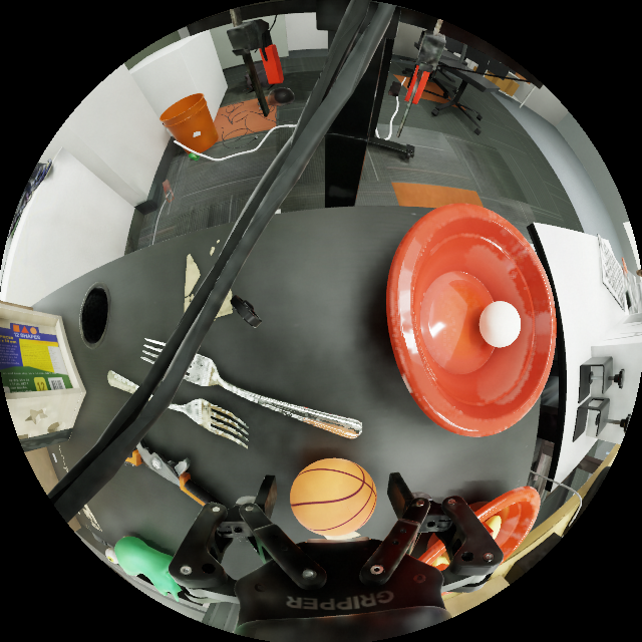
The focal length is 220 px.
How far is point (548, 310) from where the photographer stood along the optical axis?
0.124 metres

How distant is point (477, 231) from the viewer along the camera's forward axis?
5.55 inches

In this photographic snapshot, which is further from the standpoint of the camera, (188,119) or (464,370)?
(188,119)

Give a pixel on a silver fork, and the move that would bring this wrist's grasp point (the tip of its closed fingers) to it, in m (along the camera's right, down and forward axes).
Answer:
(206, 372), offset (-0.104, -0.078, 0.022)

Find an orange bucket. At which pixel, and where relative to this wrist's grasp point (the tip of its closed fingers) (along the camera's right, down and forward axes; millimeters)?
[194,129], offset (-780, -1283, 703)

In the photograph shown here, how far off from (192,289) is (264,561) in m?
0.207

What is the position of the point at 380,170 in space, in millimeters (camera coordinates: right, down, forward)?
(333, -841, 1020)

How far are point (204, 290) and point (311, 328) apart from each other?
0.398 feet

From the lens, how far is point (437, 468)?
6.15 inches

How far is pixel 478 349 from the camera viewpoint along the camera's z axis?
0.169m

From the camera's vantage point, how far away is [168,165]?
40.65 inches

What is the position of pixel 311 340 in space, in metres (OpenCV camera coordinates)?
(-0.007, 0.015, 0.171)

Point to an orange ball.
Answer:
(320, 490)

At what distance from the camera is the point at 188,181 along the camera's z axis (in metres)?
1.029

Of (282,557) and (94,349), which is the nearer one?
(282,557)

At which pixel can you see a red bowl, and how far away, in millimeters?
[438,286], 175 millimeters

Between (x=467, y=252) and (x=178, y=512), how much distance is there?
397mm

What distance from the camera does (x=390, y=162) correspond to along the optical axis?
1030 millimetres

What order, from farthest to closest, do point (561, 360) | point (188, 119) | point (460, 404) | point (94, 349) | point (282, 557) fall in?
point (188, 119) > point (561, 360) > point (94, 349) > point (460, 404) > point (282, 557)

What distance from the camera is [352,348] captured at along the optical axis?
0.557 ft

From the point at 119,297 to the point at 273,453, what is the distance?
8.97 inches
